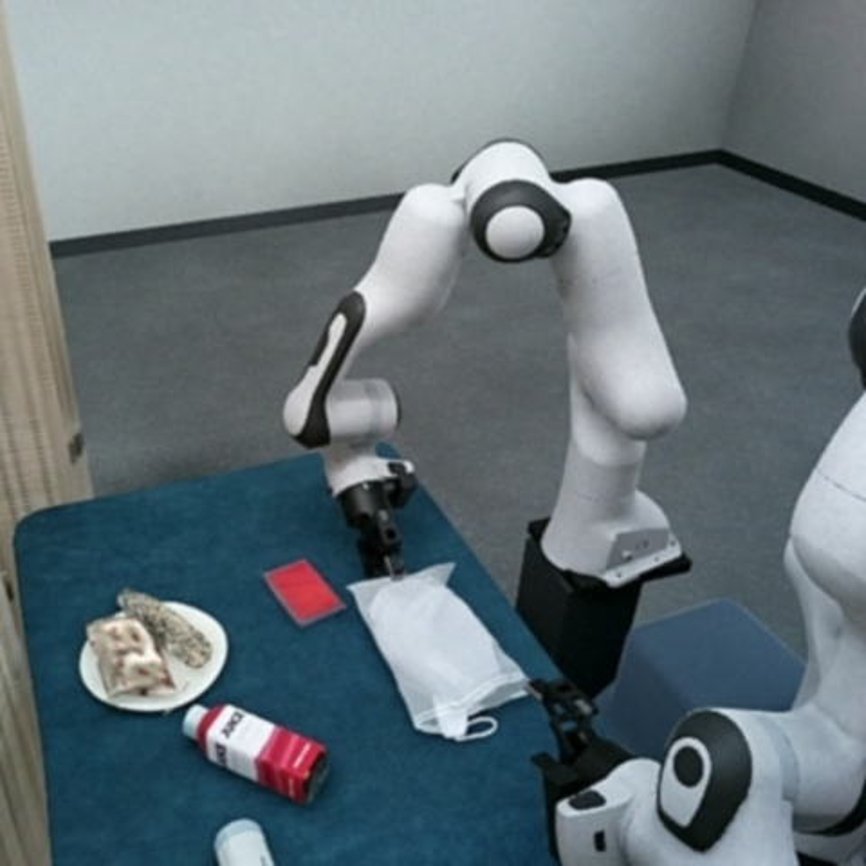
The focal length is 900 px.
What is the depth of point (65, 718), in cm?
121.9
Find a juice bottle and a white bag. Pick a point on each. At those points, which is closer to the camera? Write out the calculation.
Juice bottle: pixel (280, 762), depth ~ 109.4 cm
White bag: pixel (442, 650), depth ~ 123.2 cm
Comparison: 109.4 < 123.2
Closer: juice bottle
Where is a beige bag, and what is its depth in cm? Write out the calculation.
Pixel: (125, 661)
Edges: (97, 669), (160, 648)
Span in the image = sqrt((160 - 97)**2 + (669 - 648)**2) = 66 px
True span ~ 9.4 cm
Depth = focal length * true span / span in the image = 900 * 9.4 / 66 = 128.2 cm
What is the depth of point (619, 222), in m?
1.13
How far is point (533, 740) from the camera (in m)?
1.19
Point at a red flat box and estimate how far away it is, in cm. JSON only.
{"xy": [307, 605], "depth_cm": 138.4}
